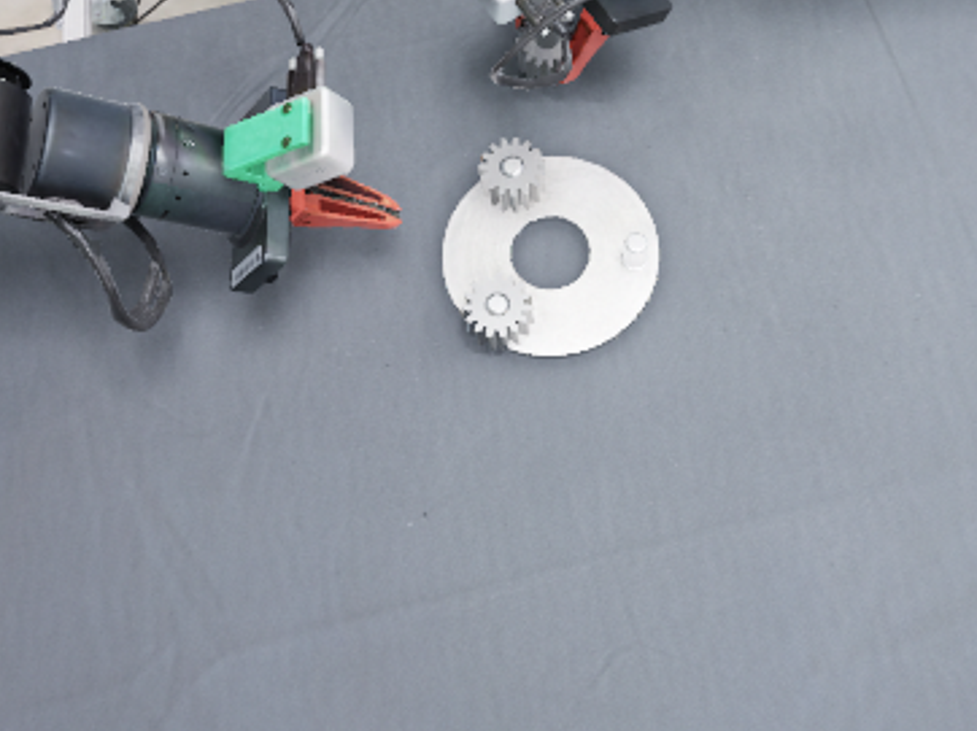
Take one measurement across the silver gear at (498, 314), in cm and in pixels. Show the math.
Physical size ~ 4.3 cm
Endpoints: (492, 281), (506, 350)
Size in the image = sqrt((506 - 492)**2 + (350 - 281)**2) = 70 px
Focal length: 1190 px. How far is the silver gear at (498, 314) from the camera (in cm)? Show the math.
Depth = focal length * physical size / size in the image = 1190 * 4.3 / 70 = 73.1 cm
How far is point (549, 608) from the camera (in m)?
0.682
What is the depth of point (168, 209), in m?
0.625
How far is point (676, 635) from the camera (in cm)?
67.2
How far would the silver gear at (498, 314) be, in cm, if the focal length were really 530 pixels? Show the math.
Depth = focal length * physical size / size in the image = 530 * 4.3 / 70 = 32.6 cm
